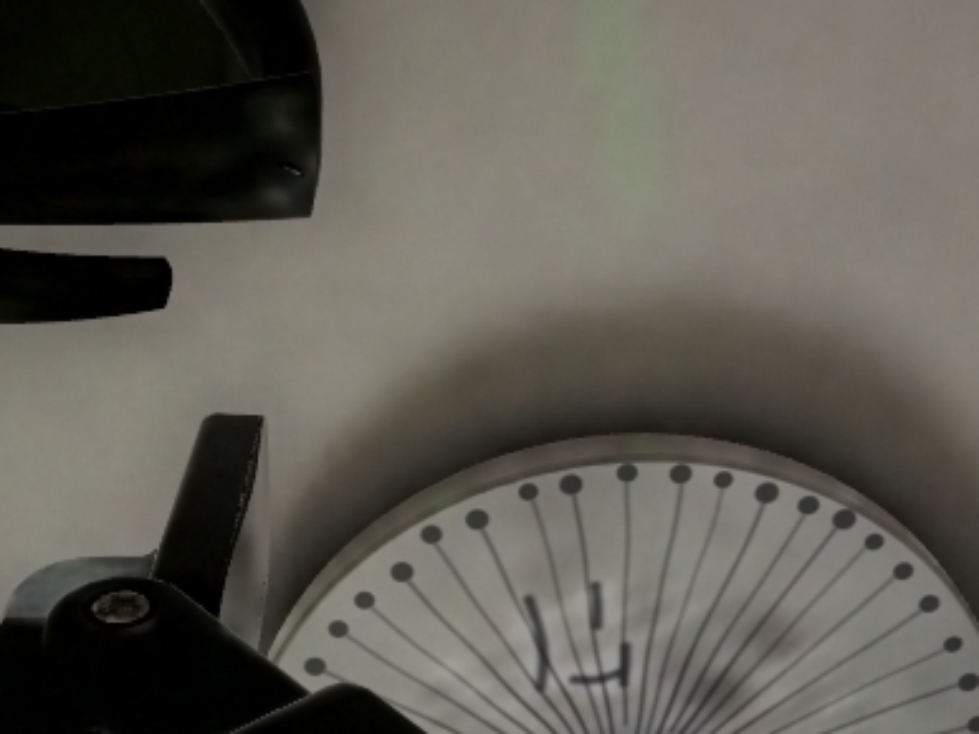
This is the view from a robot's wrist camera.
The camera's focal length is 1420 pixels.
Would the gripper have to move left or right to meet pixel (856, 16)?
Right
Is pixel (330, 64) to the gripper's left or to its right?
Left
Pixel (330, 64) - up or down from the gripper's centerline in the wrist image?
Up
